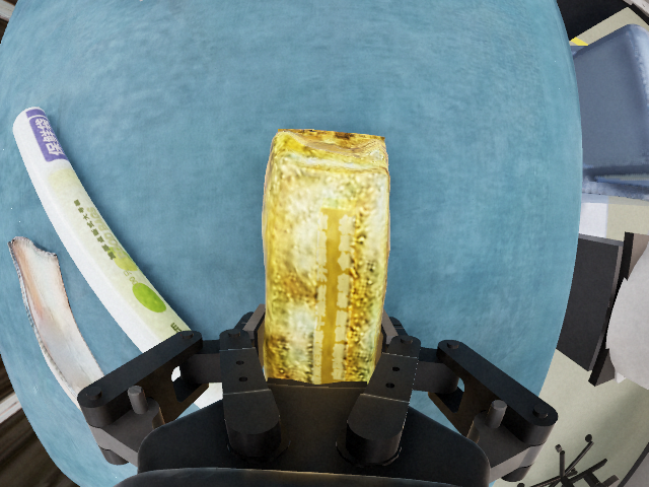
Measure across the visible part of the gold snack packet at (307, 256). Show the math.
Real size: about 5.1 cm
Endpoints: (263, 256), (389, 256)
Size in pixels = 389 - 263 = 126 px
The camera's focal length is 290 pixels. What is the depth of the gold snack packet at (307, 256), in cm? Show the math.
Depth = focal length * real size / size in pixels = 290 * 5.1 / 126 = 11.7 cm
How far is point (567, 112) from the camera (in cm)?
16.5
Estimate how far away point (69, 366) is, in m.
0.203
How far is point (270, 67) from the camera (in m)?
0.167
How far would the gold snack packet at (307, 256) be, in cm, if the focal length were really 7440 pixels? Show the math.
Depth = focal length * real size / size in pixels = 7440 * 5.1 / 126 = 301.1 cm
